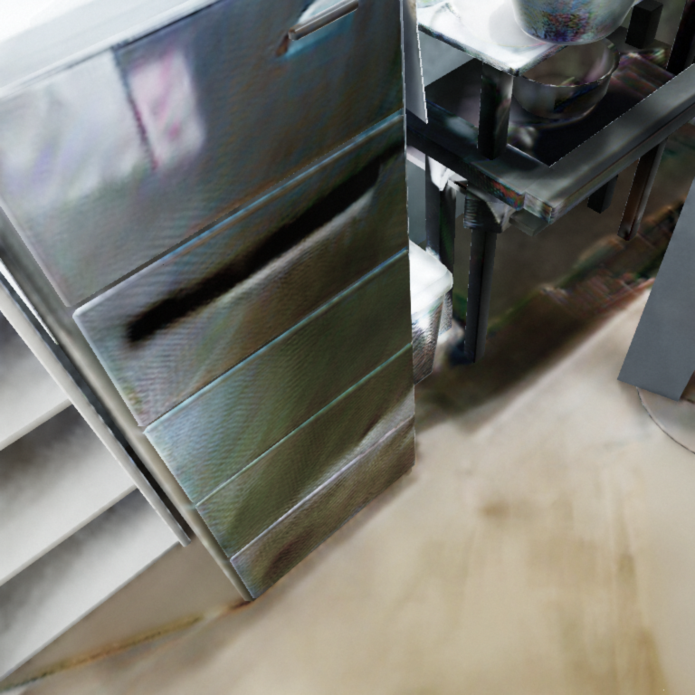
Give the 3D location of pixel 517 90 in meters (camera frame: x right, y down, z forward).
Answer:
(0.365, -0.552, 1.453)

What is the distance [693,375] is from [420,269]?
2.412ft

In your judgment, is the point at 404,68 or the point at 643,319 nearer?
the point at 404,68

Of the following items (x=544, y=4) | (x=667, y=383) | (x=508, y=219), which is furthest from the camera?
(x=667, y=383)

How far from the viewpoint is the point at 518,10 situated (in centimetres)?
105.4

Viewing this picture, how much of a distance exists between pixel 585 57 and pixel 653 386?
0.765 meters

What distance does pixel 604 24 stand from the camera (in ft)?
3.340

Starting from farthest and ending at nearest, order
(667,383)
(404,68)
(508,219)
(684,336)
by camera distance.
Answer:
(667,383), (684,336), (508,219), (404,68)

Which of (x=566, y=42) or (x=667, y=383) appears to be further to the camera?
(x=667, y=383)

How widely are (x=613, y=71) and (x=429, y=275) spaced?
1.832 ft

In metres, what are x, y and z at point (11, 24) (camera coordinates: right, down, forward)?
(-0.276, -0.265, 0.554)

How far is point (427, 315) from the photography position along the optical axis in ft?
4.826

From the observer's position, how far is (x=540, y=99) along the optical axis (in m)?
1.417

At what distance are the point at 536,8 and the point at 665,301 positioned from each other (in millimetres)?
659

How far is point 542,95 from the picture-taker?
140.6 cm

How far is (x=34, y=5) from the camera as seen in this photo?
57.2cm

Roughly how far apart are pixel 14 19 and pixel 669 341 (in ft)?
4.381

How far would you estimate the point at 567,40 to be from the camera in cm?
103.8

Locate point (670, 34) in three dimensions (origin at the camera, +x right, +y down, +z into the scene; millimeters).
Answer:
(957, -927, 2004)

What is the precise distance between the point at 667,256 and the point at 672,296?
103 mm

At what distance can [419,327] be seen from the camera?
1484 millimetres

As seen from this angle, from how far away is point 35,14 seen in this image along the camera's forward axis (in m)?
0.563
